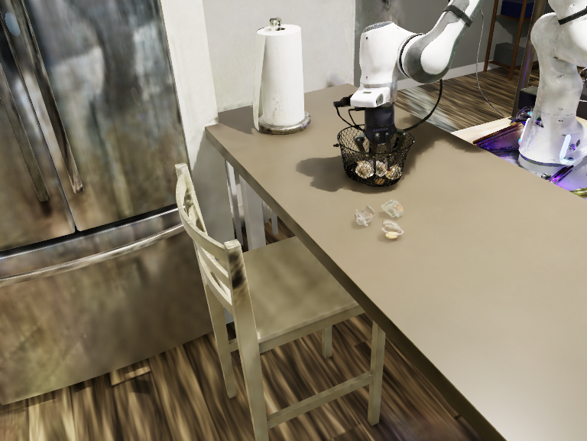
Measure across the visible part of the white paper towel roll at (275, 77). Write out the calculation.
True size ≈ 15.1 cm
Opposite edges: (253, 77), (302, 77)
Size in pixels = 302 - 253 = 49 px
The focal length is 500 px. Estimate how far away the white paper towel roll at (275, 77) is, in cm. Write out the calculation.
Distance from the camera = focal length * true size / size in pixels = 500 * 15.1 / 49 = 154.1 cm
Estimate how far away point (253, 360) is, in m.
1.291
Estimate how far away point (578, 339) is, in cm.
82.9
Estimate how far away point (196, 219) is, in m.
1.433
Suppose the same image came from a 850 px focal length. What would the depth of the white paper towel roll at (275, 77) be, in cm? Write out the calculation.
Distance from the camera = focal length * true size / size in pixels = 850 * 15.1 / 49 = 261.9 cm
